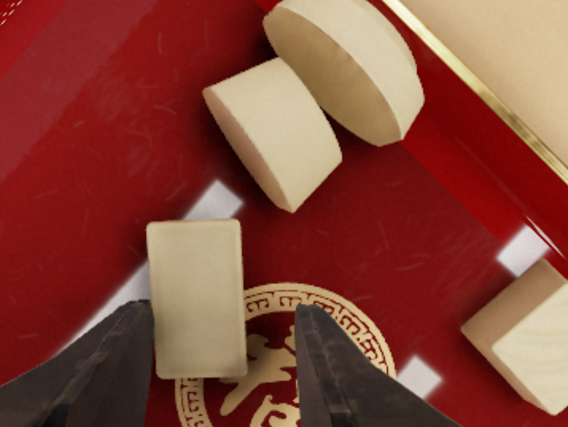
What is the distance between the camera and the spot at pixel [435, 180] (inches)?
approx. 6.4 inches
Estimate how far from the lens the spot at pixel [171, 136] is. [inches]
approx. 6.2 inches
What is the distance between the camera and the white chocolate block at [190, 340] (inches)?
approx. 6.0 inches
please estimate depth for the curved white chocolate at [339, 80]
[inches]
approx. 5.6 inches
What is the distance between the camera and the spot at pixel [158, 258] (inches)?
approx. 5.8 inches
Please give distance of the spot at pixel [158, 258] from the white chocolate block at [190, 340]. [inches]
approx. 0.8 inches
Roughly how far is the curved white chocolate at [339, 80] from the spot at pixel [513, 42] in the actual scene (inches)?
approx. 1.9 inches
